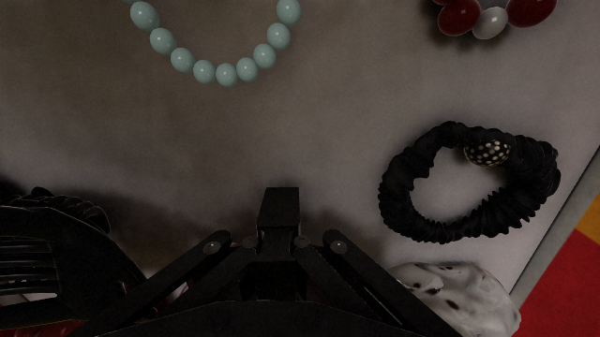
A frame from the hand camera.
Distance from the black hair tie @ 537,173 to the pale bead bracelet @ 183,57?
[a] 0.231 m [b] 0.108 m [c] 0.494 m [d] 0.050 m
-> [b]
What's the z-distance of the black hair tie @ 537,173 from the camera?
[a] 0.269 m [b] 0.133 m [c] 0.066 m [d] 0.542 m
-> [c]
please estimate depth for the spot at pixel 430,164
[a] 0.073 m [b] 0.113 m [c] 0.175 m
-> [a]
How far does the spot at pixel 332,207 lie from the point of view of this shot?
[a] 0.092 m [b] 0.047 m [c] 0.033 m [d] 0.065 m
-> [a]
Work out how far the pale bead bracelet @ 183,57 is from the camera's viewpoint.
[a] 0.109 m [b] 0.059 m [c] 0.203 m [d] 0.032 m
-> [b]
